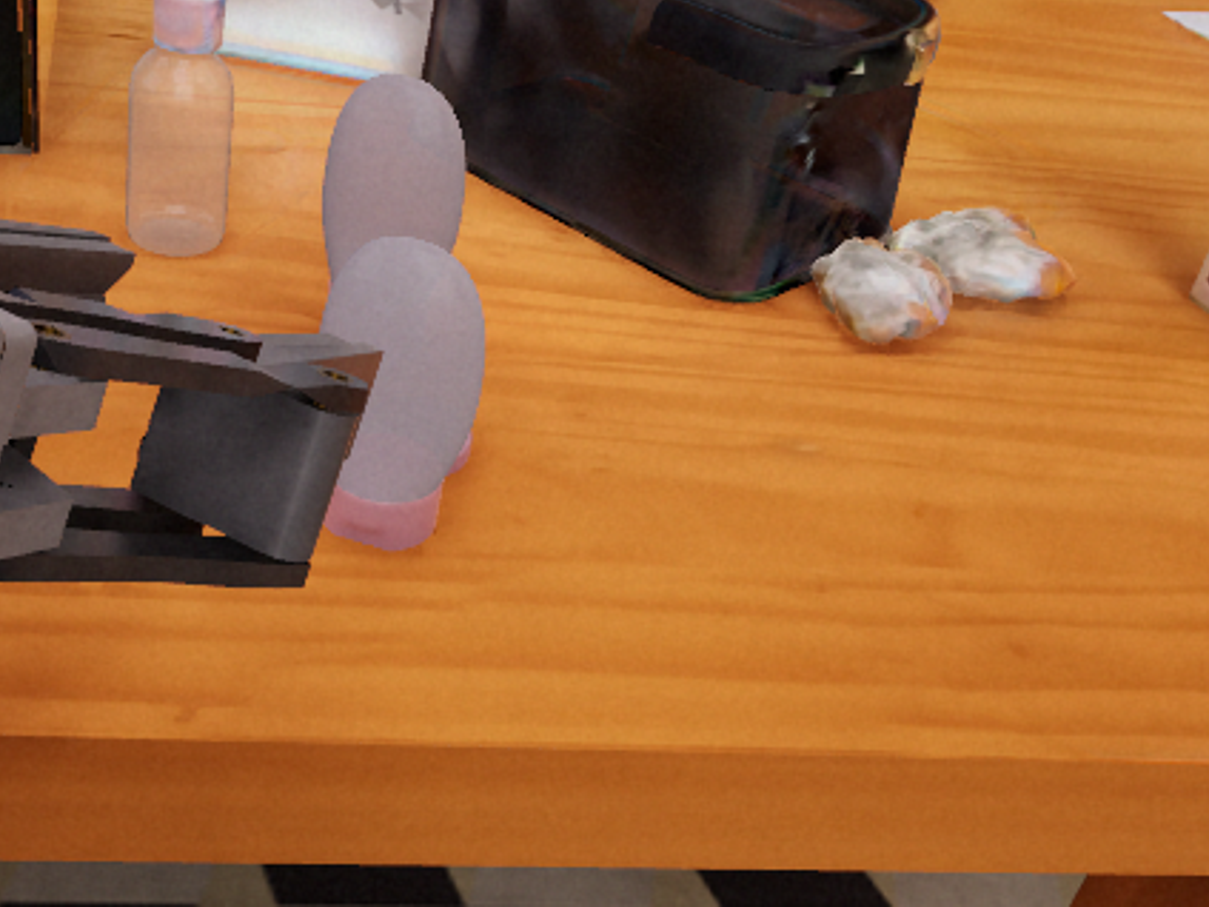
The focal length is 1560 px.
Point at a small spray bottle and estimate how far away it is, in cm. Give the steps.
Location: (195, 126)
Opposite edges: (129, 148), (230, 152)
Span in the image = √((230 − 129)² + (152 − 148)²) = 101 px
Physical span ≈ 3.2 cm
Distance = focal length × physical span ÷ span in the image = 1560 × 3.2 ÷ 101 = 49.4 cm
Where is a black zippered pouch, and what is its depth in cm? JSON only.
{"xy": [657, 47], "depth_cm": 51.6}
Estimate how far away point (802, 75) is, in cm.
49.1
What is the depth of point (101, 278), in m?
0.316
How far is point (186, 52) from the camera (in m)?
0.475
